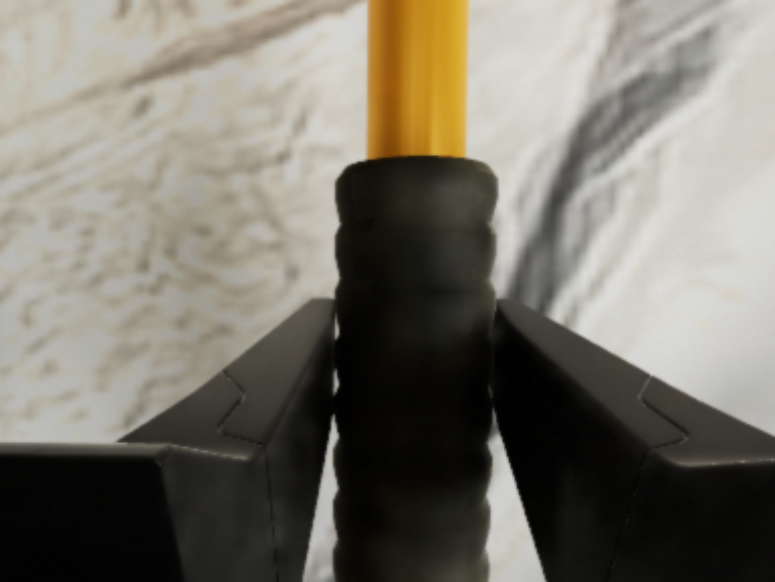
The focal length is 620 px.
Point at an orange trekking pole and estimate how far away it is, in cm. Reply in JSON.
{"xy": [388, 437], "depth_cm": 9.4}
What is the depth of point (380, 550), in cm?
9.6
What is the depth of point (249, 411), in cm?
6.7
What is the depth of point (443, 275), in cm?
9.2
